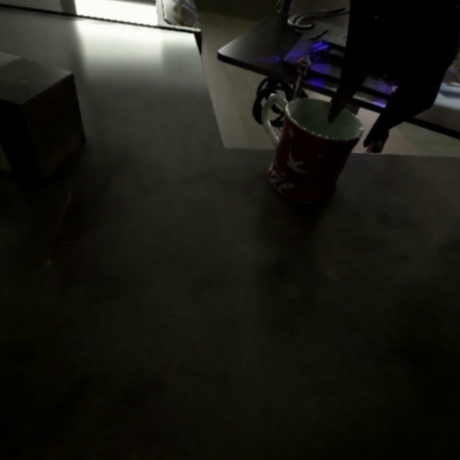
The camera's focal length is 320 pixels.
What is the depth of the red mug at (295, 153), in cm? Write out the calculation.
Physical size ≈ 12.7 cm
Edge pixels: (278, 191), (322, 99)
Size in the image = √((322 - 278)² + (191 - 99)²) = 102 px
Depth = focal length · physical size / size in the image = 320 · 12.7 / 102 = 39.8 cm
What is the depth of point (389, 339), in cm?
29.1
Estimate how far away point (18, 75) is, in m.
0.314
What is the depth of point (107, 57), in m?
0.579
